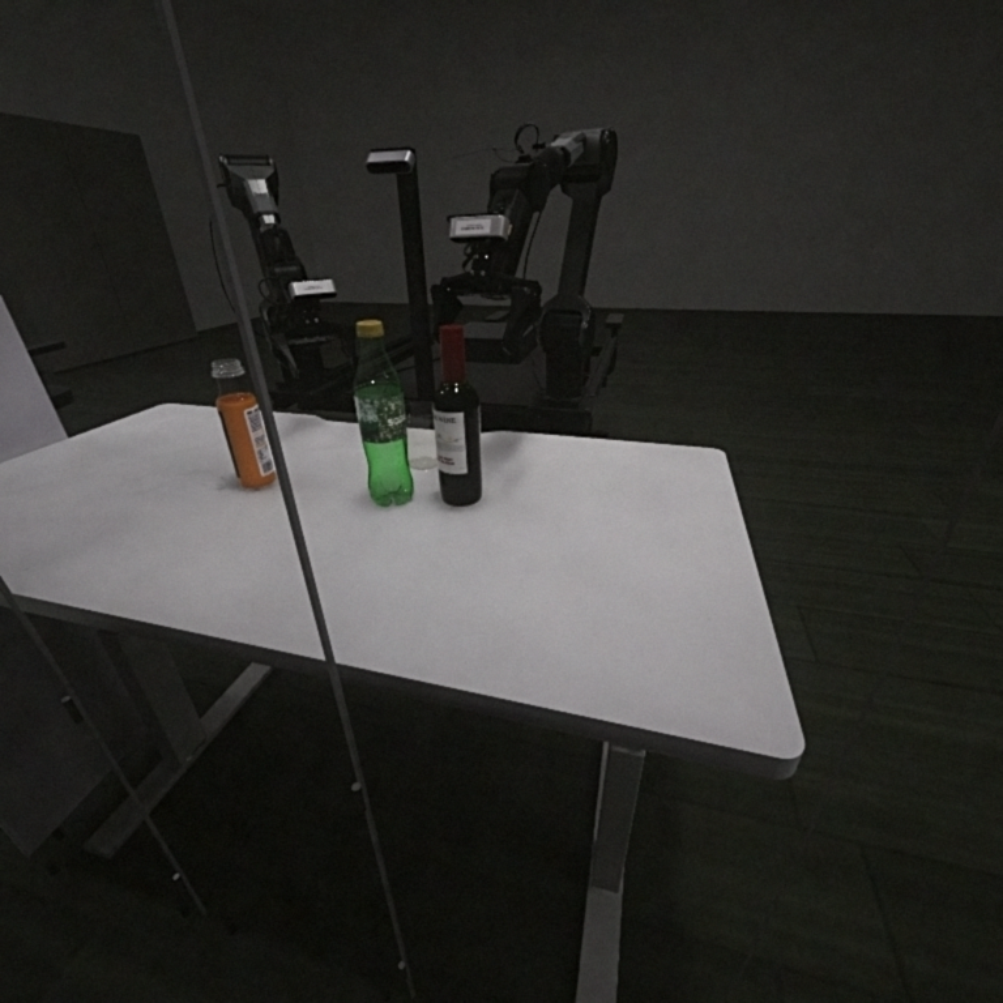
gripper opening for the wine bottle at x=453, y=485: 59 millimeters.
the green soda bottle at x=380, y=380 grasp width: 59 millimeters.
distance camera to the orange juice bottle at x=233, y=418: 711 millimeters.
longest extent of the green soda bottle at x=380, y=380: 237 millimeters.
